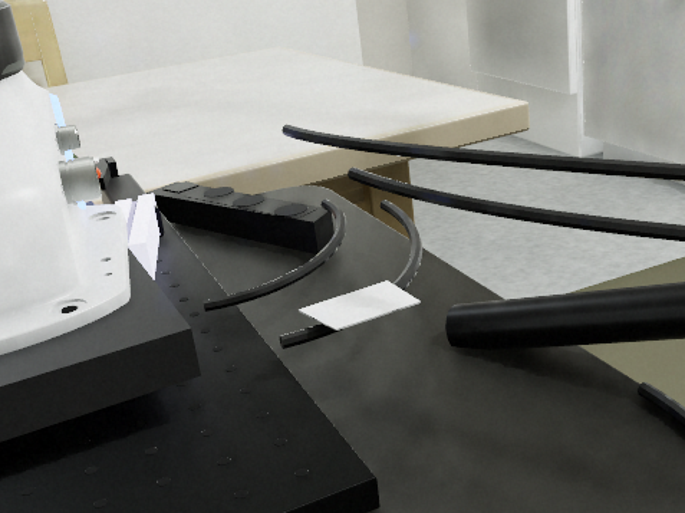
Report the depth value at pixel (119, 361). In inches, please. Number only. 14.8
camera to pixel (665, 483) distance pls
In inches, please. Number only. 13.6
Looking at this photo, what's the depth of pixel (122, 38)? In inches, please. Number only. 62.8
How much farther away does pixel (523, 292) sit than pixel (214, 170)? In inches, please. Number only. 55.8
Would pixel (122, 131) be farther from the viewpoint than pixel (467, 199)? yep
Please compute the straight-line distance between pixel (119, 361) and pixel (122, 38). In inches, please. Number only. 52.5
dist pixel (665, 483) to pixel (214, 170)? In inches, please. Number only. 22.1
